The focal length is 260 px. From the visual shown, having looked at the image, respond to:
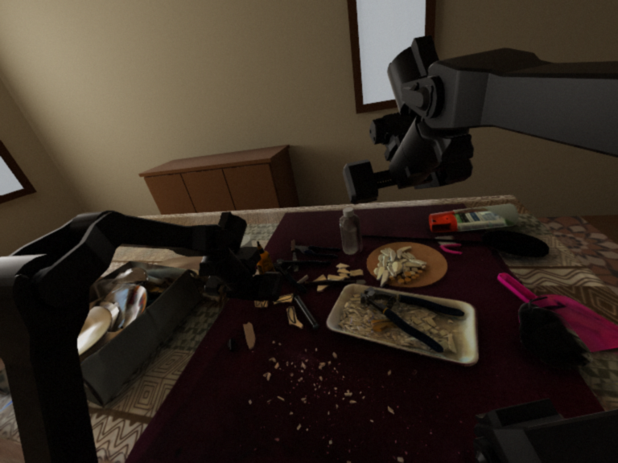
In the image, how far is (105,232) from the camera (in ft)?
0.933

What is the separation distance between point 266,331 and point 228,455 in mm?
232

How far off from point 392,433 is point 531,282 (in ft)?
1.541

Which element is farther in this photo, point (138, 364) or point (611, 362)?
point (138, 364)

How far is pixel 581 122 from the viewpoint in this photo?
13.7 centimetres

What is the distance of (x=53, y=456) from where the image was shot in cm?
23.3

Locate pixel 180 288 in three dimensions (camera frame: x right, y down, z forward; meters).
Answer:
(-0.322, 0.142, 0.664)

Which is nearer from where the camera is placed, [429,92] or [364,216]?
[429,92]

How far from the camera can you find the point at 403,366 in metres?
0.477

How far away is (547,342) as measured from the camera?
1.383ft

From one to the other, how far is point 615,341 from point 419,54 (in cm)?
57.6

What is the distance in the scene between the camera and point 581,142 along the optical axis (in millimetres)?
139

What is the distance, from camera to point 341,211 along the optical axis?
1.094 metres

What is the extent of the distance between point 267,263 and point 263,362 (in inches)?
10.41

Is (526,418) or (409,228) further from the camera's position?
(409,228)

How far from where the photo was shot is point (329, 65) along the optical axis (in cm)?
204.4

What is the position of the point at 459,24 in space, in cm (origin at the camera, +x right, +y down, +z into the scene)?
(99.1, -136.9, 174.6)

